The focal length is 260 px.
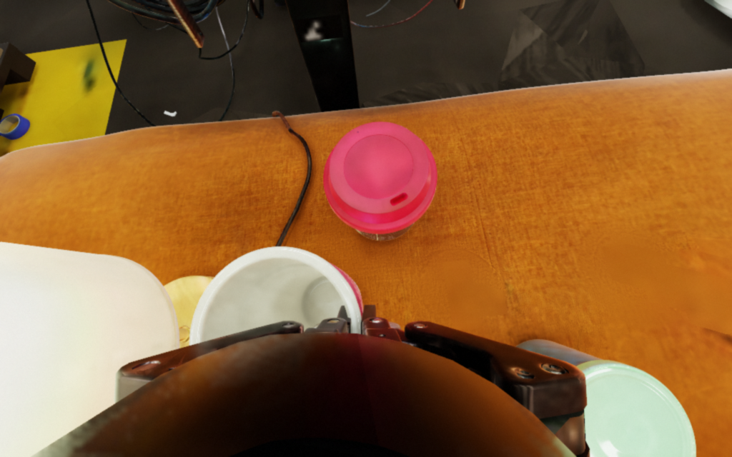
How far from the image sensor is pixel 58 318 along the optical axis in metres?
0.115

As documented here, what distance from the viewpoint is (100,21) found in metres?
1.126

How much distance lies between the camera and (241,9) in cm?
109.0

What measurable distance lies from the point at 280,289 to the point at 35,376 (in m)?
0.128

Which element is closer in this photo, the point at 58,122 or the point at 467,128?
the point at 467,128

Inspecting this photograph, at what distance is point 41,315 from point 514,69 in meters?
1.192

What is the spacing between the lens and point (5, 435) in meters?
0.092

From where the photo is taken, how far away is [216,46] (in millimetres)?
1038

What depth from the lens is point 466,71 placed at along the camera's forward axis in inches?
36.27

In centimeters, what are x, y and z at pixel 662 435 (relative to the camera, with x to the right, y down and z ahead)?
(19.5, 13.6, 17.1)

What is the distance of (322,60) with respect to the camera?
0.422m

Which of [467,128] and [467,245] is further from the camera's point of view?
[467,128]

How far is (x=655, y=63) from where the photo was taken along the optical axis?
87.8 centimetres

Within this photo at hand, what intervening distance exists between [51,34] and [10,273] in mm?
1793

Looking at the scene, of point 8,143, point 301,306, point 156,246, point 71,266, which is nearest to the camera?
point 71,266

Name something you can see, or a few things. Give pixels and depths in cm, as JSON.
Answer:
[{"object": "lamp cord", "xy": [309, 177], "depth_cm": 33.4}]

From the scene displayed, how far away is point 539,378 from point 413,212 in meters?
0.149

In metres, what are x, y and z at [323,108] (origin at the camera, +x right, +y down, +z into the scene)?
(-0.086, -0.241, 0.523)
